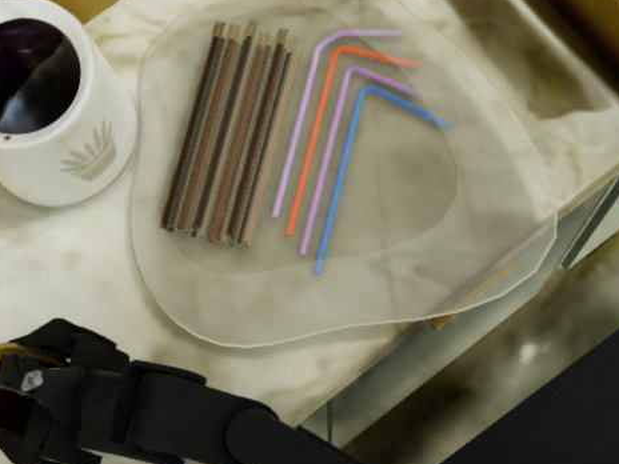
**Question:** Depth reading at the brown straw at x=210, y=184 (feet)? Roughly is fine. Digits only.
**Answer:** 4

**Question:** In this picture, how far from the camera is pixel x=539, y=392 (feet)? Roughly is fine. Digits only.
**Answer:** 6

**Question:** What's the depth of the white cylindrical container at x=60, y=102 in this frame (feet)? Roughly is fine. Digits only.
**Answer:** 4

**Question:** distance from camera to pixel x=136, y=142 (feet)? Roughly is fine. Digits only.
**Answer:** 4

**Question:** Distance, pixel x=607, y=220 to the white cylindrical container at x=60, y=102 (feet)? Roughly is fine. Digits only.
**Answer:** 3

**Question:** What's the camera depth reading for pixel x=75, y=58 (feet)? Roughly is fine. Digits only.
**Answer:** 4

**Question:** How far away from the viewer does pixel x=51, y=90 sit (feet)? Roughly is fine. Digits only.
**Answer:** 4

